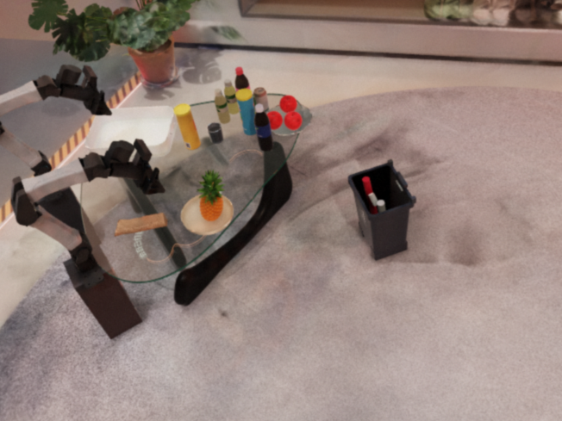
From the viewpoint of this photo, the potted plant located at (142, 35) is 2.8 metres away.
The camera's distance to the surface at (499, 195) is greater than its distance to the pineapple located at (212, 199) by 0.5 metres.
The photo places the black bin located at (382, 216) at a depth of 2.2 metres.
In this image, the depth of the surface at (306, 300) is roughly 2.4 metres.
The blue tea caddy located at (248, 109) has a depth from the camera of 2.4 metres.
